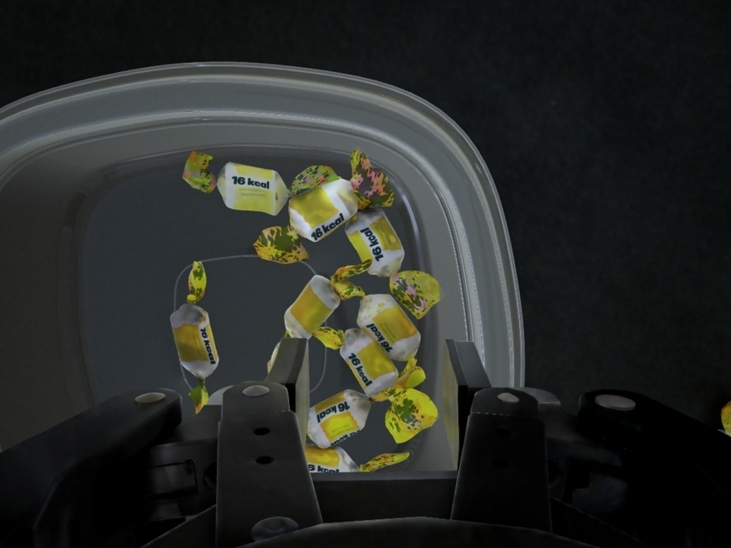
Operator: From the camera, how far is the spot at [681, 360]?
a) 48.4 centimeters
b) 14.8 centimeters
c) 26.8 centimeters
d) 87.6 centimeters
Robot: c)
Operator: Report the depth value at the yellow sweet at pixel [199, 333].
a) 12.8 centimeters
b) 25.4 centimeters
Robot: b)
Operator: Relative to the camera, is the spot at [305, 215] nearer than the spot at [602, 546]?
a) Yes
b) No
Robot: b)
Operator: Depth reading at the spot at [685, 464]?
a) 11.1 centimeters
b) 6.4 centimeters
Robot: a)
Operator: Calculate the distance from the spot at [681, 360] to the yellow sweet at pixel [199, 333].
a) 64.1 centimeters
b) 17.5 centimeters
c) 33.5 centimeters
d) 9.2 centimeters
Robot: b)
